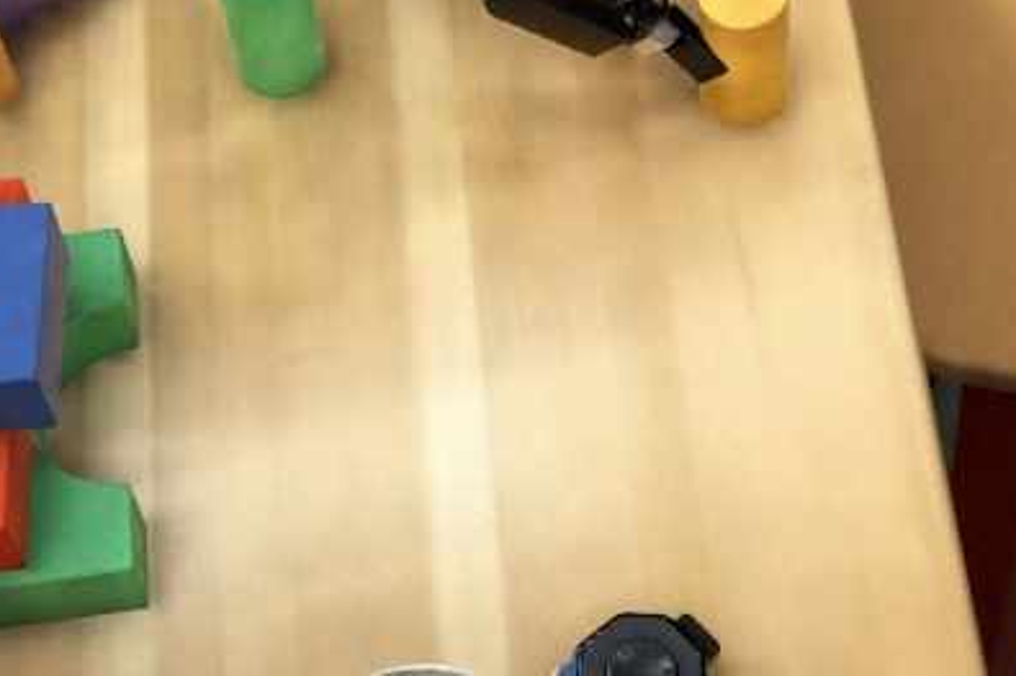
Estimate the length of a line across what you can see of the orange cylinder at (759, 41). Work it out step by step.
True span ≈ 3.6 cm
Edge pixels: (704, 41), (789, 41)
Span in the image = 789 − 704 = 85 px
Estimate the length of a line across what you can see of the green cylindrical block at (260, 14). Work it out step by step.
True span ≈ 3.6 cm
Edge pixels: (226, 21), (313, 4)
Span in the image = √((313 − 226)² + (21 − 4)²) = 89 px
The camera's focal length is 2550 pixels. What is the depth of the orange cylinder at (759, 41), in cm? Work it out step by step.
Depth = focal length × true span ÷ span in the image = 2550 × 3.6 ÷ 85 = 108.0 cm
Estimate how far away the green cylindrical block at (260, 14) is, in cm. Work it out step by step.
Depth = focal length × true span ÷ span in the image = 2550 × 3.6 ÷ 89 = 103.1 cm
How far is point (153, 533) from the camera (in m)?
0.98
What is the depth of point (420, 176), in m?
1.07
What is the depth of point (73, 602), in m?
0.95
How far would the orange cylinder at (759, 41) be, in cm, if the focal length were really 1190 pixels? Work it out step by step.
Depth = focal length × true span ÷ span in the image = 1190 × 3.6 ÷ 85 = 50.4 cm
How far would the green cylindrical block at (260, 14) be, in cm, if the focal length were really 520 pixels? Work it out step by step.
Depth = focal length × true span ÷ span in the image = 520 × 3.6 ÷ 89 = 21.0 cm
